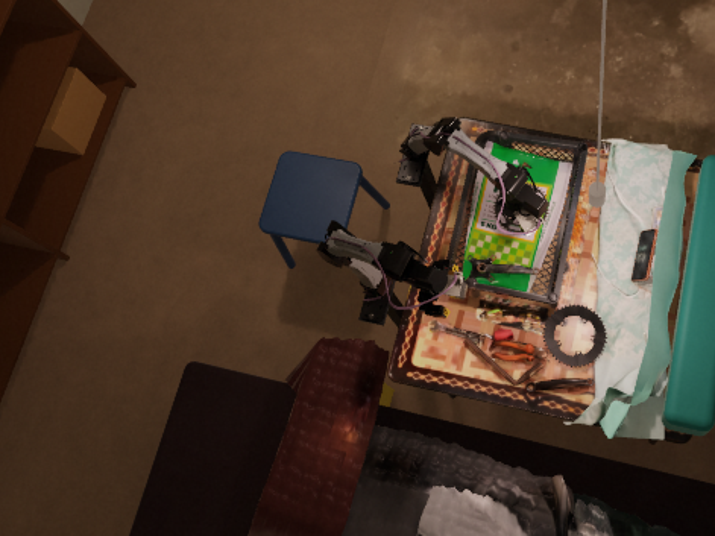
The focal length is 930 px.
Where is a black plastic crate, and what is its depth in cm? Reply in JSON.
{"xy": [577, 169], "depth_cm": 282.3}
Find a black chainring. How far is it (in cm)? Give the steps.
Pixel: (589, 313)
Opposite edges: (554, 314), (596, 356)
Size in the image = √((596 - 554)² + (356 - 314)²) = 59 px
Actual size ≈ 17.1 cm
Depth = focal length · actual size / size in the image = 930 · 17.1 / 59 = 269.5 cm
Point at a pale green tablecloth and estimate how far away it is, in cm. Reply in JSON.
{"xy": [629, 304], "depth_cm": 273.1}
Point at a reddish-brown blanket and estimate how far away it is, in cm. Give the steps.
Pixel: (334, 454)
Opposite edges: (283, 431), (365, 450)
Size in the image = √((365 - 283)² + (450 - 431)²) = 84 px
Actual size ≈ 26.9 cm
Depth = focal length · actual size / size in the image = 930 · 26.9 / 84 = 297.8 cm
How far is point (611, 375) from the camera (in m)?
2.66
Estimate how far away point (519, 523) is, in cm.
265.9
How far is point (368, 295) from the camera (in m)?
2.87
